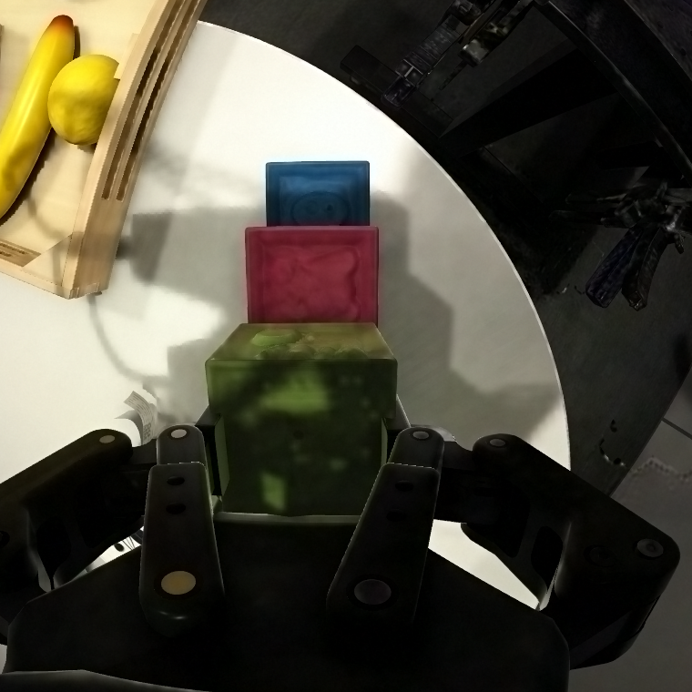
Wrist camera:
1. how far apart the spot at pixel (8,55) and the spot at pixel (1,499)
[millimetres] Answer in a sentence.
Measured in 3D, the distance from the spot at pixel (8,55) to the spot at pixel (1,499) is 356 millimeters.
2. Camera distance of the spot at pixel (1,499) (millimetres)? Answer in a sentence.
In camera coordinates, the spot at pixel (1,499) has a depth of 65 millimeters.
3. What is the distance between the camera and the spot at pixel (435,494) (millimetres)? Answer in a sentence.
The spot at pixel (435,494) appears at a camera distance of 75 millimeters.
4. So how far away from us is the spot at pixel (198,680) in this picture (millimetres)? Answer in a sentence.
From where the picture was taken, the spot at pixel (198,680) is about 41 millimeters away.
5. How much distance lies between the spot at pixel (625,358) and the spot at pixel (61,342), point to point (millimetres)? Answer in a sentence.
The distance of the spot at pixel (625,358) from the spot at pixel (61,342) is about 1334 millimeters.
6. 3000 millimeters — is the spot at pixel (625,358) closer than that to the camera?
yes
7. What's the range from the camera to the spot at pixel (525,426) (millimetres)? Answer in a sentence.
The scene depth at the spot at pixel (525,426) is 314 millimeters.
